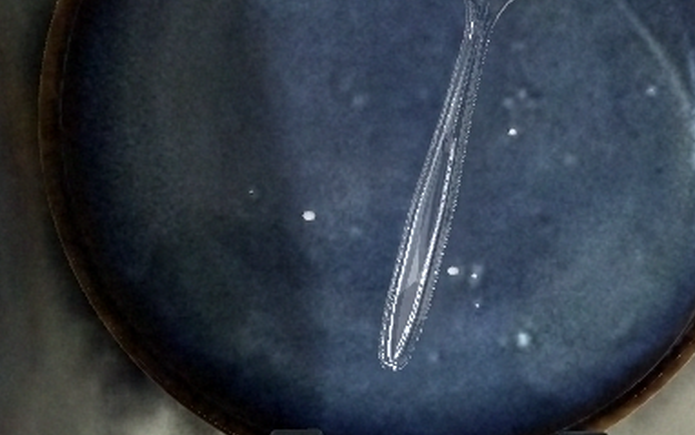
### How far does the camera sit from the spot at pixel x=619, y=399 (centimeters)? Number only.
21.8

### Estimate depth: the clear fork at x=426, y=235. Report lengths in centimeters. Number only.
22.7

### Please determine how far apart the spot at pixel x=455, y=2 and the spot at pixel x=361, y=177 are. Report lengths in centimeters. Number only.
6.4

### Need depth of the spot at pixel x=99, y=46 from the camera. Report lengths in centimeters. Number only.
24.1

